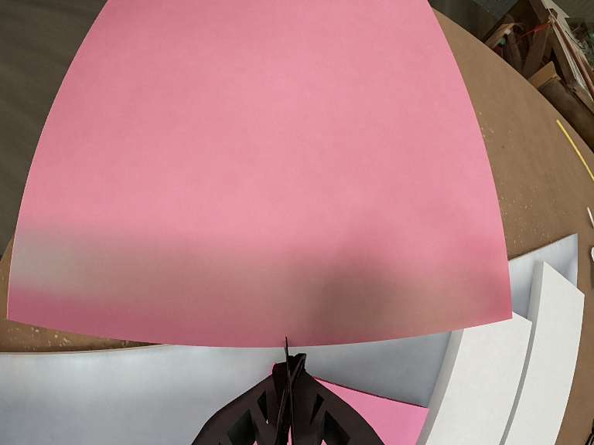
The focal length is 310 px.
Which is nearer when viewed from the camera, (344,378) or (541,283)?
(344,378)

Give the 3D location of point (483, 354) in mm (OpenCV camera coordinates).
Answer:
(165, 116, 220)

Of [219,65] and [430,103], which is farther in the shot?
[430,103]

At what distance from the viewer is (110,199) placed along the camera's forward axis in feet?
0.29

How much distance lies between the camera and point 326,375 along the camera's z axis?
0.659 ft

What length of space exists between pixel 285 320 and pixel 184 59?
0.355ft

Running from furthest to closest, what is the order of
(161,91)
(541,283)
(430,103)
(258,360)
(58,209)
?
1. (541,283)
2. (258,360)
3. (430,103)
4. (161,91)
5. (58,209)

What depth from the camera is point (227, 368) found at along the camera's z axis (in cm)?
18.6

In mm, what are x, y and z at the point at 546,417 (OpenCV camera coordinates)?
(288, 226, 221)

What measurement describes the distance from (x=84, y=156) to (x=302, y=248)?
0.276 feet

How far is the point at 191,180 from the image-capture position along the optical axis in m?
0.10

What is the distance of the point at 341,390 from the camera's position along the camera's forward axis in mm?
185

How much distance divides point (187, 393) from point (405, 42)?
254 millimetres

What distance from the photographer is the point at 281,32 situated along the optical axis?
12.5 centimetres

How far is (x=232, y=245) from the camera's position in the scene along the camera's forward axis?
94 mm

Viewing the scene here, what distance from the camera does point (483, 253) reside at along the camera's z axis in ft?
0.38

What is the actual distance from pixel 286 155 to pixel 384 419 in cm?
19.6
